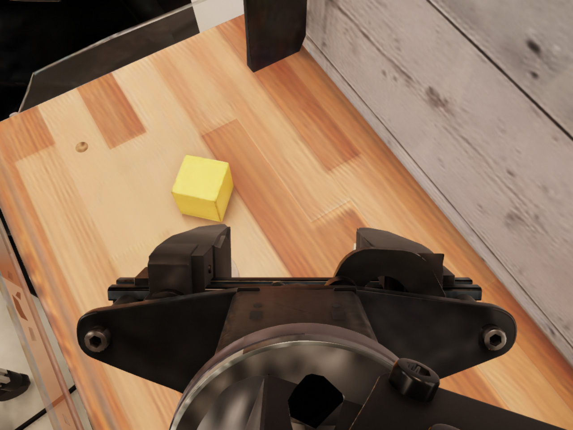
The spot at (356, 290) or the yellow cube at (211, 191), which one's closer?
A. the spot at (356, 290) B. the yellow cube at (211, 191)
A. the spot at (356, 290)
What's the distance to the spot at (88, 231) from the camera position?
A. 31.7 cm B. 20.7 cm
A. 31.7 cm
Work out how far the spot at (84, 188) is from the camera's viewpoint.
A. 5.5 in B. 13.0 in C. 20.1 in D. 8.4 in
B. 13.0 in
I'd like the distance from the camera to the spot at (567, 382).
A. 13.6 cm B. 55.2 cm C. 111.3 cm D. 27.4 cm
D. 27.4 cm
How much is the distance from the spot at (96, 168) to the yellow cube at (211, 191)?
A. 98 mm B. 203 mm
A. 98 mm
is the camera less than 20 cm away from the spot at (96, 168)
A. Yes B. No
B. No
